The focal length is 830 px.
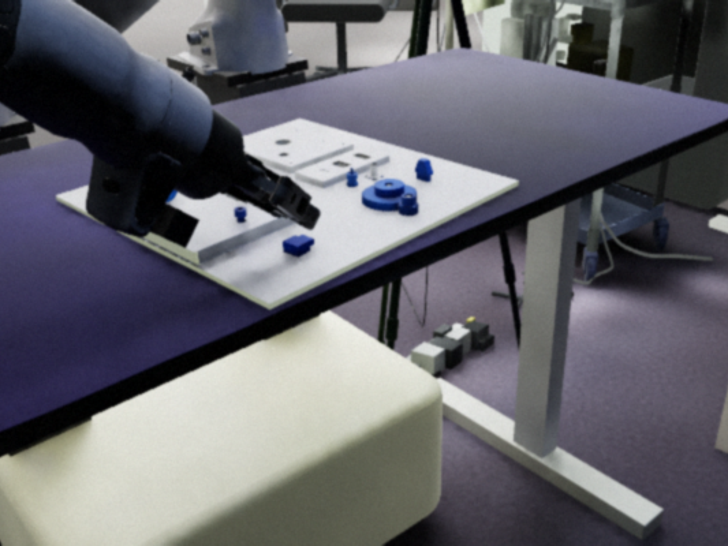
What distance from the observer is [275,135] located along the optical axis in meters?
1.122

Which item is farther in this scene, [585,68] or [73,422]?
[585,68]

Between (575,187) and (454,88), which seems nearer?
(575,187)

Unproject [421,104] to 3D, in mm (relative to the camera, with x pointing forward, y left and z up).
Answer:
(1288, -89, 261)

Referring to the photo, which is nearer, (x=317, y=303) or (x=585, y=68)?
(x=317, y=303)

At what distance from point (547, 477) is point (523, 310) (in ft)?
1.229

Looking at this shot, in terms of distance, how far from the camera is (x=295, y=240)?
2.698 feet

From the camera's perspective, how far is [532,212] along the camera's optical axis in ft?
3.123

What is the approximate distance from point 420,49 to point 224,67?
0.392 m

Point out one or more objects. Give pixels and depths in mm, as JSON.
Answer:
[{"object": "cart", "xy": [594, 231], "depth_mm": 2451}, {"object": "light stand", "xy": [391, 320], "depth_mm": 1710}, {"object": "blue rectangular block", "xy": [298, 246], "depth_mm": 812}]

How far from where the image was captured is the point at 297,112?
126.6cm

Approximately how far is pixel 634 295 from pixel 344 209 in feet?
5.656

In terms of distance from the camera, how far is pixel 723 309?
2.345 m

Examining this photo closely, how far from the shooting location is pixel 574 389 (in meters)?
2.030

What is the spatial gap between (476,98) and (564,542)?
87.2cm

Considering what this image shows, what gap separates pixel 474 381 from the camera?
2.074 meters

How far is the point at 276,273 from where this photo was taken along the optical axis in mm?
788

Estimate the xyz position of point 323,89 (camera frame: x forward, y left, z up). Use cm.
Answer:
(137.8, 6.8, 30.4)
